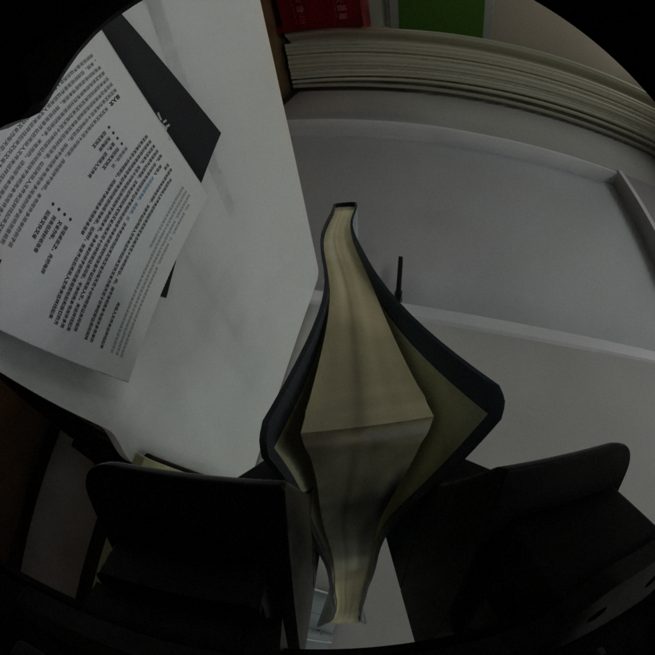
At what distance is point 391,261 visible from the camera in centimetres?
106.2

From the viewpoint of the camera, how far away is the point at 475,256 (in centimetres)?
104.0

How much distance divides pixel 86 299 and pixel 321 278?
89.6cm

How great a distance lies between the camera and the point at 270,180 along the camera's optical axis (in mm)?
522

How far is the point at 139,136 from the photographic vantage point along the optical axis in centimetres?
18.7

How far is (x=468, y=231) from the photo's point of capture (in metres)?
1.110

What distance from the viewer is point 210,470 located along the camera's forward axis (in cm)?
47.4

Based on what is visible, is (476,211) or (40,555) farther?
(476,211)

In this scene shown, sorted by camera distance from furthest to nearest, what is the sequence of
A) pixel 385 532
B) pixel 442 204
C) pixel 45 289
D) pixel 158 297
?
1. pixel 442 204
2. pixel 158 297
3. pixel 45 289
4. pixel 385 532

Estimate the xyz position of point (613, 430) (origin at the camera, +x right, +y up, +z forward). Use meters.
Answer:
(0.719, -0.259, 0.588)

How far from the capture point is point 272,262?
595 mm

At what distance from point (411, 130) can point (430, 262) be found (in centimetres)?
92.6

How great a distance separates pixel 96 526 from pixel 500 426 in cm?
75.9

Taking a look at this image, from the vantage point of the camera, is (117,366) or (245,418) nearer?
(117,366)

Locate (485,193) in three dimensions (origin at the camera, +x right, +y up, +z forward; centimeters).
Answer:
(67.5, 57.0, 122.8)

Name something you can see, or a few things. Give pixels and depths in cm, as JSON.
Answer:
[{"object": "dark blue-grey book", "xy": [402, 431], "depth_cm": 4.5}]

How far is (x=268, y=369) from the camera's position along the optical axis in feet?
2.166

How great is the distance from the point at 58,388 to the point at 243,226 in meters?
0.344
